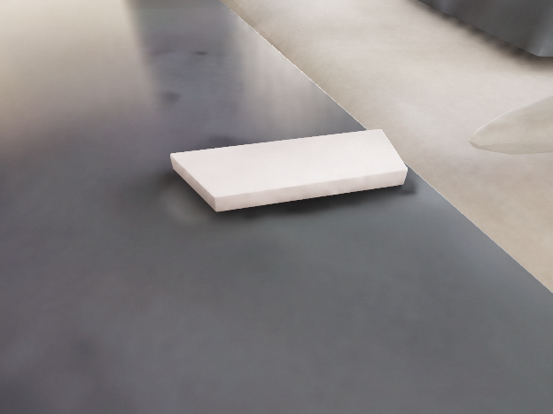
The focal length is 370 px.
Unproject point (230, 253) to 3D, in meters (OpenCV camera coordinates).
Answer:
(-0.014, 0.015, 0.115)

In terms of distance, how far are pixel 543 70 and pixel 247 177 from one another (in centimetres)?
31.5

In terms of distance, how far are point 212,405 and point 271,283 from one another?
3.5 centimetres

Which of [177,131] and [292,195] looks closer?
[292,195]

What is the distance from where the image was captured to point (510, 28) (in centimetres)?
32.9

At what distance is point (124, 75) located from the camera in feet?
0.686

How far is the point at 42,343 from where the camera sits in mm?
93

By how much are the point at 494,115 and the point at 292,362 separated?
23.8cm

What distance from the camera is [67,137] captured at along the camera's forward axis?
0.163 meters

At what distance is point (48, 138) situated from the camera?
163 mm

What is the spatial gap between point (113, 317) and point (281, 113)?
0.116 metres

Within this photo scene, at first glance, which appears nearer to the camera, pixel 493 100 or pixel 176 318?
pixel 176 318

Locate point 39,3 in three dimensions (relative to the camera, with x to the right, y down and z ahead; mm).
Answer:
(-212, -183, 321)

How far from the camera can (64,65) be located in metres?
0.222

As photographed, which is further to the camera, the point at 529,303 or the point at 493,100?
the point at 493,100

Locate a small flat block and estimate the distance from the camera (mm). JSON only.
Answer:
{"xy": [334, 161], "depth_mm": 135}

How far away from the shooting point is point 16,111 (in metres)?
0.182

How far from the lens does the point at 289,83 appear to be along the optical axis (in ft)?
0.648
